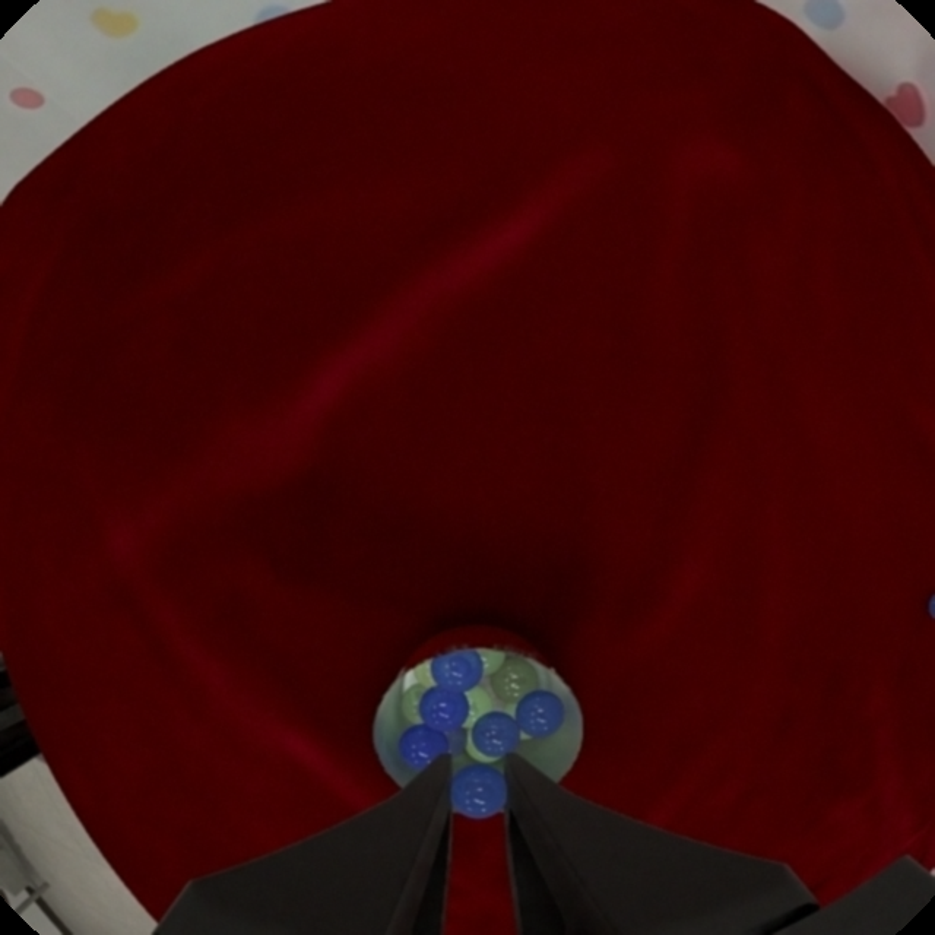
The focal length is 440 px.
To grasp the green marble at (522, 678), the jaws have to slide right.
Moving straight along its axis, the tool tip reaches the level of the green marble at (522, 678) after 1 inch.
